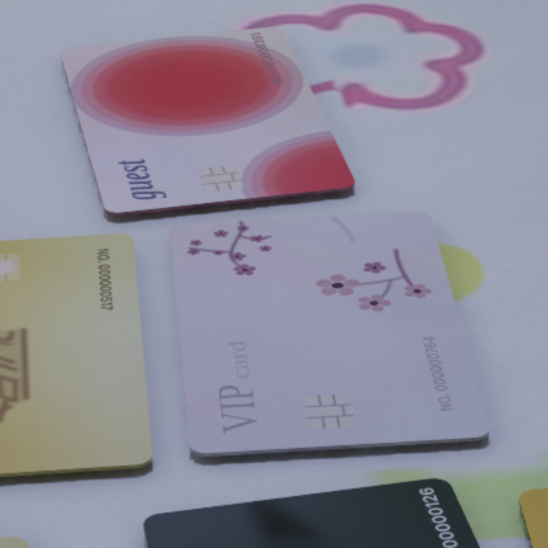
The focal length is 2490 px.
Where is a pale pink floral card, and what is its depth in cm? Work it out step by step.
Pixel: (329, 367)
Edge pixels: (180, 341), (461, 324)
Span in the image = sqrt((461 - 180)^2 + (341 - 324)^2) = 282 px
Actual span: about 5.4 cm
Distance = focal length * actual span / span in the image = 2490 * 5.4 / 282 = 47.7 cm
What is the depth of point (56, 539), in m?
0.43
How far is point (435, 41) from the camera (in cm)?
60.0
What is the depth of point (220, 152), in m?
0.55
